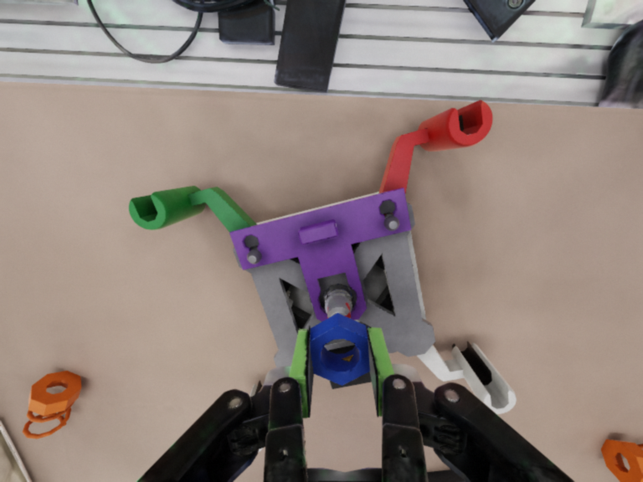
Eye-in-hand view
The spot at pixel (475, 166) vs the nut near (356, 362): is the first one nearer the camera? Answer yes or no.
no
The orange coil spring ring near (38, 396) or the spot at pixel (185, 120): which one is nearer the camera?
spot at pixel (185, 120)
Determine the distance from the orange coil spring ring near (38, 396) to the lock plate near (360, 217). (in m)
0.357
